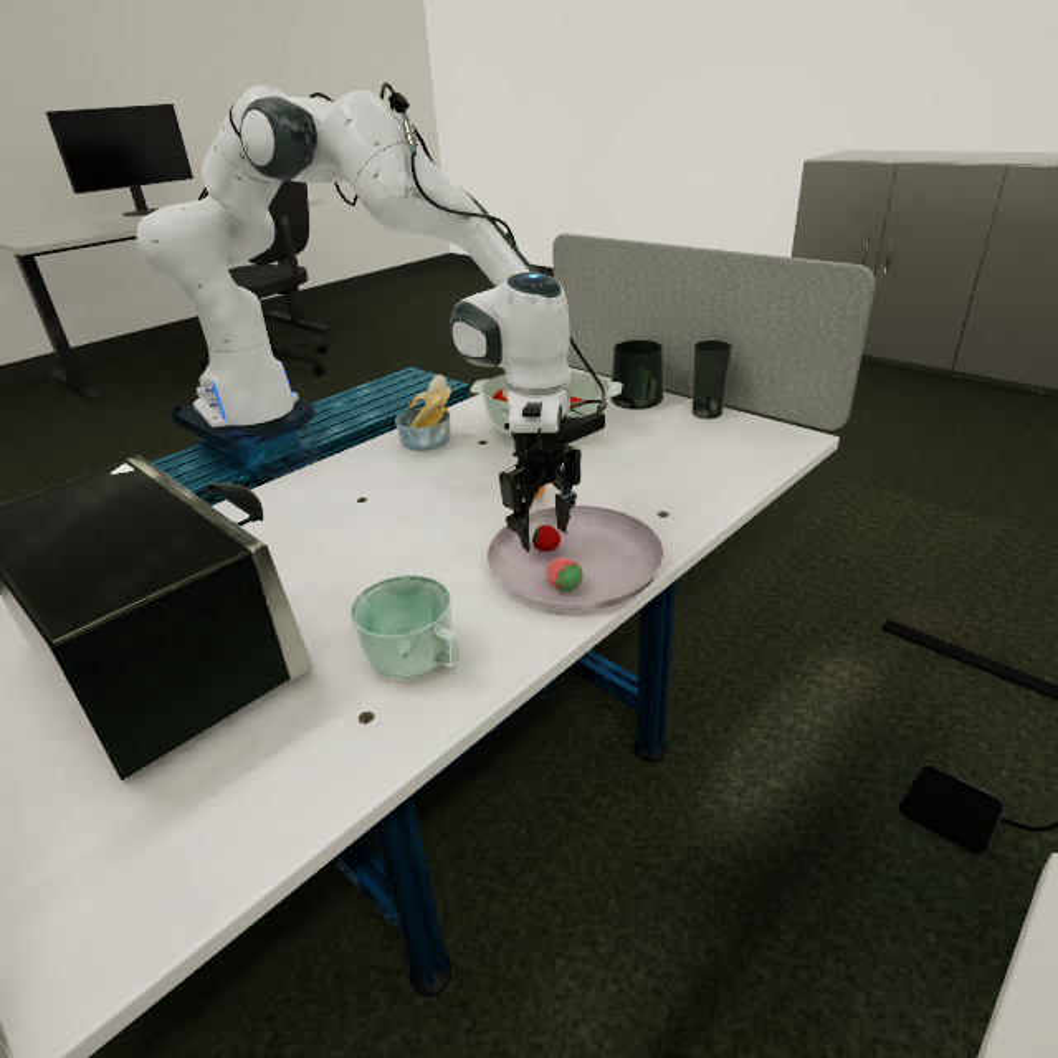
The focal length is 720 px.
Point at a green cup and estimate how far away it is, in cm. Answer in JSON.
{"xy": [397, 643], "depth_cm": 85.5}
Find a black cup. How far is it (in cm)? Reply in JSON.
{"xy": [713, 362], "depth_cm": 145.2}
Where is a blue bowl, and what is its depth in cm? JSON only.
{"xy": [419, 443], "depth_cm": 144.9}
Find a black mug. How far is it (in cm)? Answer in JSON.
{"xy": [643, 389], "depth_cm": 155.6}
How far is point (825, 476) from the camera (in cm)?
246.9
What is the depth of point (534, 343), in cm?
90.6
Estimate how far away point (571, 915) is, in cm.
122.3
